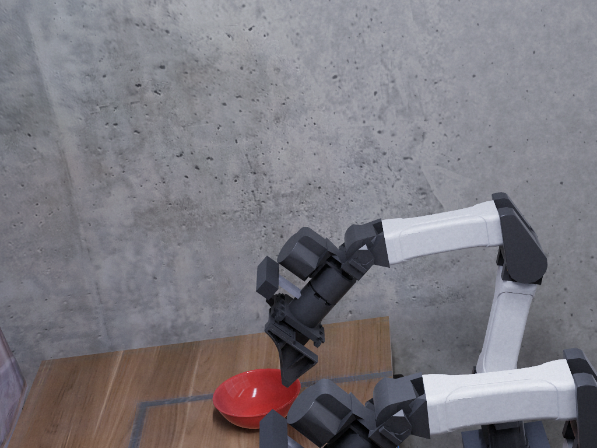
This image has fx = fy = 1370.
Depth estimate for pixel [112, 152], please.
8.7 feet
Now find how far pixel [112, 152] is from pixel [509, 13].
2.6 feet
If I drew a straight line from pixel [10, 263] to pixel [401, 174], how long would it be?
2.6 feet
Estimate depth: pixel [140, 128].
8.6 feet
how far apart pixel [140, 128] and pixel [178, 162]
0.3 feet
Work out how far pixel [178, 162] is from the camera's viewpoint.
8.7 feet
